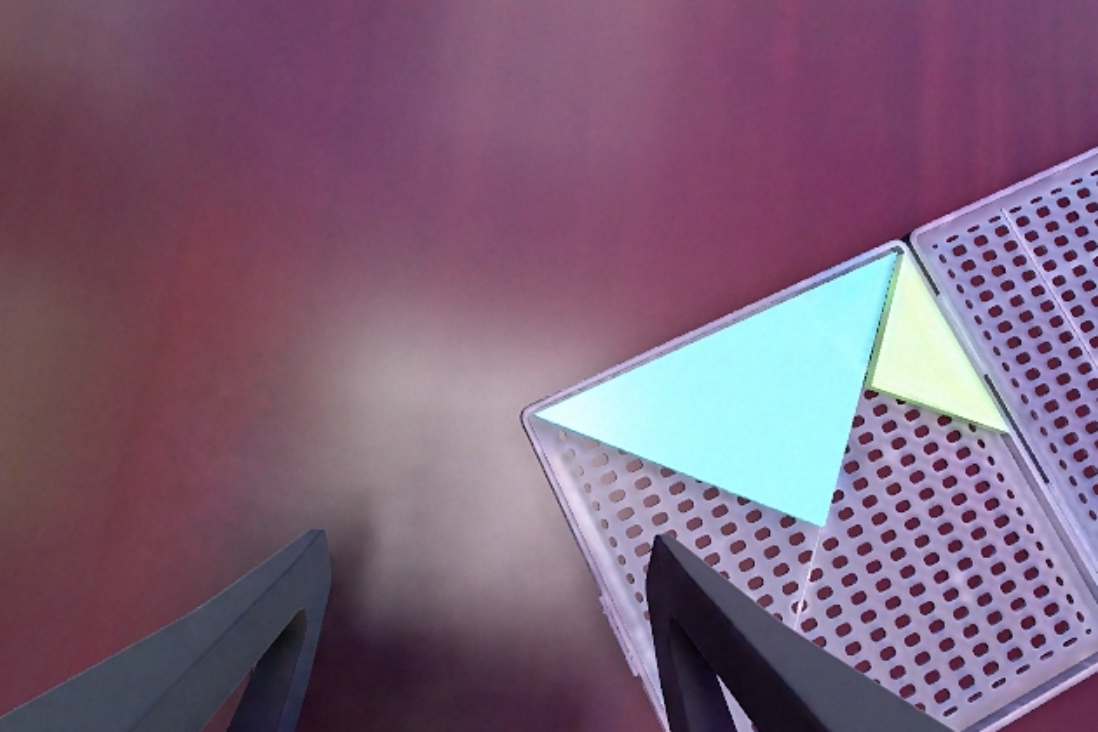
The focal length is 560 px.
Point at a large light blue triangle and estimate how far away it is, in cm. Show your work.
Pixel: (725, 424)
Edge pixels: (714, 333), (798, 519)
Size in pixels = sqrt((798 - 714)^2 + (519 - 333)^2) = 204 px
Actual size: about 6.4 cm
Distance = focal length * actual size / size in pixels = 560 * 6.4 / 204 = 17.6 cm
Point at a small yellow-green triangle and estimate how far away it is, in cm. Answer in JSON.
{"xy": [908, 356], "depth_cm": 18.5}
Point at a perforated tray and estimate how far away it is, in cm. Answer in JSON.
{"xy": [1018, 455], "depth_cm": 18.4}
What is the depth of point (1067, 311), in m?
0.196
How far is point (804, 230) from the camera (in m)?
0.196
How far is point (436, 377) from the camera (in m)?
0.181
